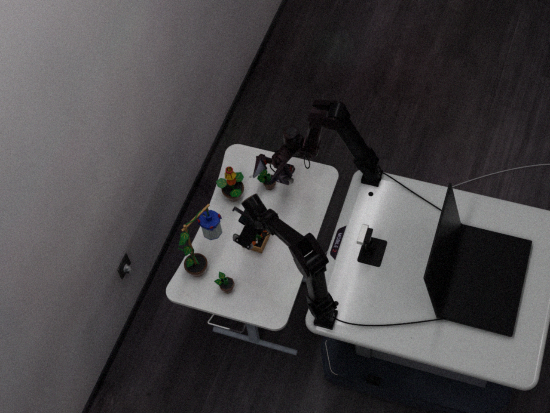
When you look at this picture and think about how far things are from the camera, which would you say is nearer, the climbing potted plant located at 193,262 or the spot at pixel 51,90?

the spot at pixel 51,90

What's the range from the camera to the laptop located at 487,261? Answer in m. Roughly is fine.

3.2 metres

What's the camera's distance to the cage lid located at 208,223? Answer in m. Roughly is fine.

3.2 metres

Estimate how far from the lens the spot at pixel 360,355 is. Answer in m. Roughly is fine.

3.7 metres

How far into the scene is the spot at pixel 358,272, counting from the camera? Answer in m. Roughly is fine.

3.3 metres

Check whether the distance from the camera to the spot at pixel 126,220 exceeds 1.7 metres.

yes

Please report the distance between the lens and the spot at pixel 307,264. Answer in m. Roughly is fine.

2.8 metres

